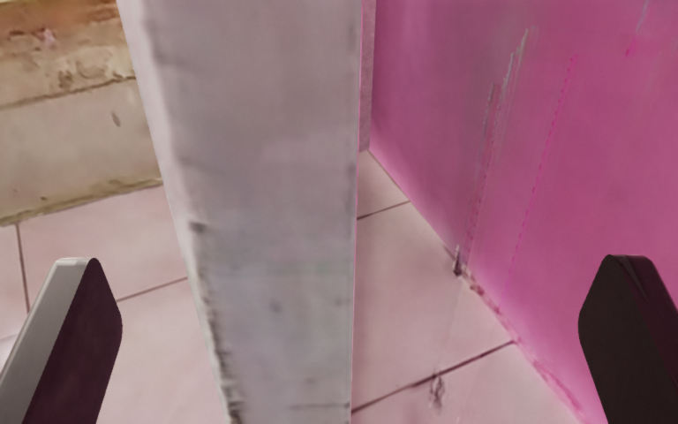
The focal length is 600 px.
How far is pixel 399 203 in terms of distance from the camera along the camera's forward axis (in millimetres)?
1017

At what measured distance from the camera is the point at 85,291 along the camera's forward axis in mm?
96

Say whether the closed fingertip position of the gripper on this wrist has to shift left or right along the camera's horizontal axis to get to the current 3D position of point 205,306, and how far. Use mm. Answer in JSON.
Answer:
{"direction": "left", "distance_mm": 33}

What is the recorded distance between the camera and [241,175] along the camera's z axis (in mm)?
114

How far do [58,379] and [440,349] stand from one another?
0.757 metres

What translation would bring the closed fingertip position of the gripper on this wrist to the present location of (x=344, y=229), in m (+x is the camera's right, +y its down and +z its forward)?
(-0.001, -0.002, 0.008)

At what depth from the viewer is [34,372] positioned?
0.271 ft

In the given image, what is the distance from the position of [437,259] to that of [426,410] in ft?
0.834

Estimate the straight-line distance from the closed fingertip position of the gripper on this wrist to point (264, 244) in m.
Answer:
0.020

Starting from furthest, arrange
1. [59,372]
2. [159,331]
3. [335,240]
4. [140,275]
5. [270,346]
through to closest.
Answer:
[140,275] > [159,331] > [270,346] > [335,240] > [59,372]

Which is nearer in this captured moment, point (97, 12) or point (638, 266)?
point (638, 266)

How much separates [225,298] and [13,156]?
0.918m

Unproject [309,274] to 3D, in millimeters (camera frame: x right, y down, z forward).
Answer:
(-7, 14, 133)

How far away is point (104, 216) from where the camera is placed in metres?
0.993

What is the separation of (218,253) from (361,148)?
998mm

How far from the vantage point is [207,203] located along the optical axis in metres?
0.119

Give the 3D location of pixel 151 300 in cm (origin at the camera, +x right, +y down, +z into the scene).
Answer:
(-26.9, 12.7, 86.5)

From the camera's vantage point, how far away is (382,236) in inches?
37.83

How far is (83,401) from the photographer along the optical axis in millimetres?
96

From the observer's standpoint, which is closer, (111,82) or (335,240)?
(335,240)

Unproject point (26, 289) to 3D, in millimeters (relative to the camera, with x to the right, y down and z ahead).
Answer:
(-455, 113, 880)

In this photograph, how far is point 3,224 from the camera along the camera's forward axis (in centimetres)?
97.8

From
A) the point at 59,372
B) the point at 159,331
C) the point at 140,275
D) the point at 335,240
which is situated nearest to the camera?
the point at 59,372

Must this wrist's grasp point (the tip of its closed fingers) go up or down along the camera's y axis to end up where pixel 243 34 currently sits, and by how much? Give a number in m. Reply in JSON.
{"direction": "up", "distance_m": 0.033}

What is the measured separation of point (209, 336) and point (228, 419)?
0.041 metres

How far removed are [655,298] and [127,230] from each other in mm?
961

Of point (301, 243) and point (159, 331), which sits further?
point (159, 331)
